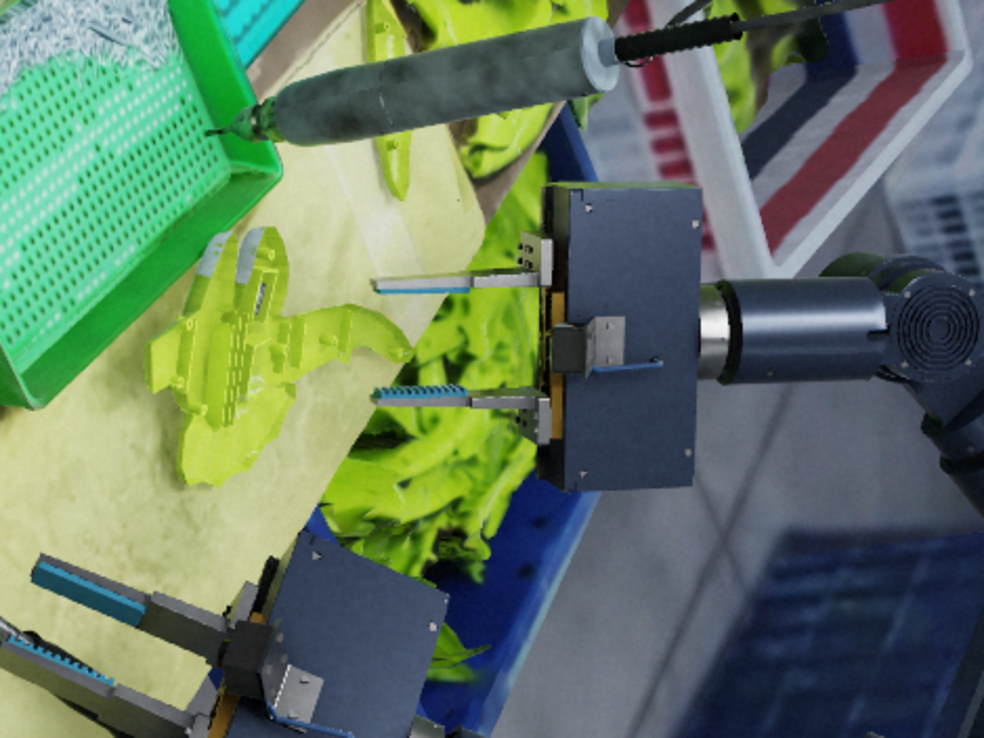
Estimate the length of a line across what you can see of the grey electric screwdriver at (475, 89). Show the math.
Actual size ≈ 3.3 cm
Endpoints: (466, 41), (481, 117)
Apparent size = √((481 − 466)² + (117 − 41)²) = 77 px
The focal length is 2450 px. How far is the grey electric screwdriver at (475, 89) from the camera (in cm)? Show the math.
Depth = focal length × actual size / apparent size = 2450 × 3.3 / 77 = 105.0 cm
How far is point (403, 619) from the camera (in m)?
1.07
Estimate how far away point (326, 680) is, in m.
1.04
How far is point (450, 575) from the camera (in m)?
1.96
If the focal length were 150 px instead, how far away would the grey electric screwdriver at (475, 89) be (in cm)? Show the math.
Depth = focal length × actual size / apparent size = 150 × 3.3 / 77 = 6.4 cm
